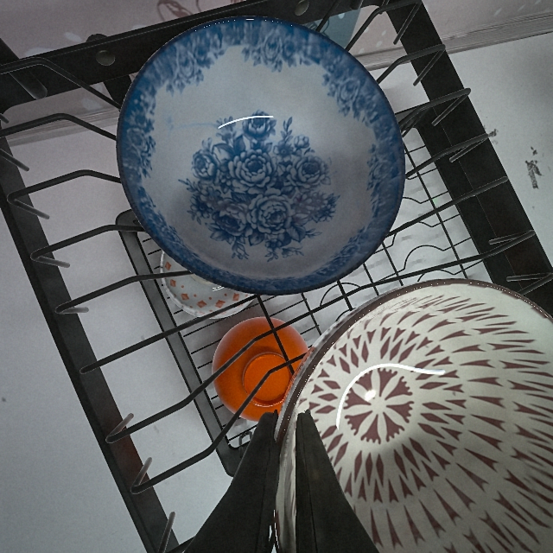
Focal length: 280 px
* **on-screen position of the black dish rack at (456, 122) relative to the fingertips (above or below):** above
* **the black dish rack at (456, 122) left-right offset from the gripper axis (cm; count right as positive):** 8.4
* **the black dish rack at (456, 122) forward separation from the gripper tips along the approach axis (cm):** 10.3
